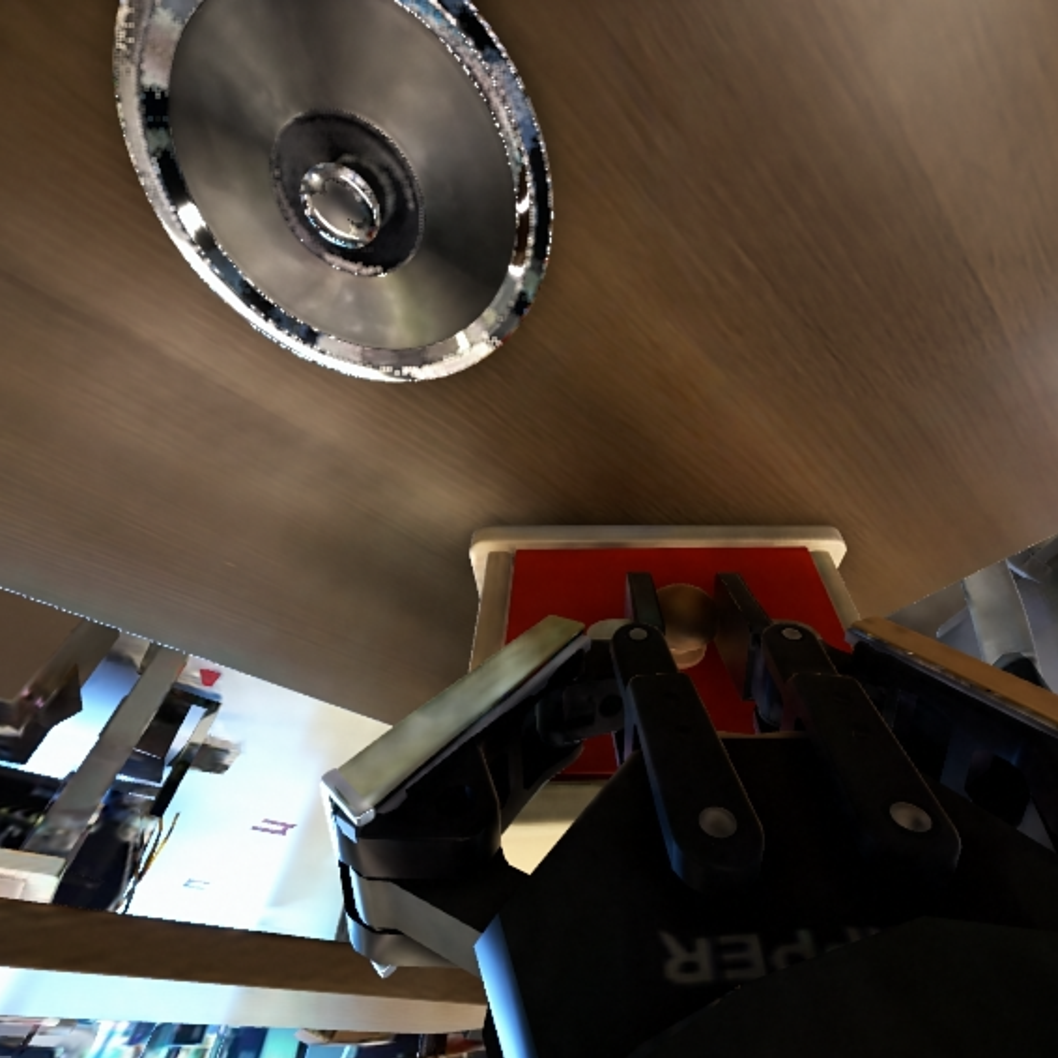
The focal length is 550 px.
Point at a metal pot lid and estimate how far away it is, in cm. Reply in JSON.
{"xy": [271, 124], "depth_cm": 12.4}
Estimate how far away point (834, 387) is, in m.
0.178
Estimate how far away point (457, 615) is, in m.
0.255
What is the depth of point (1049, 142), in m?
0.133
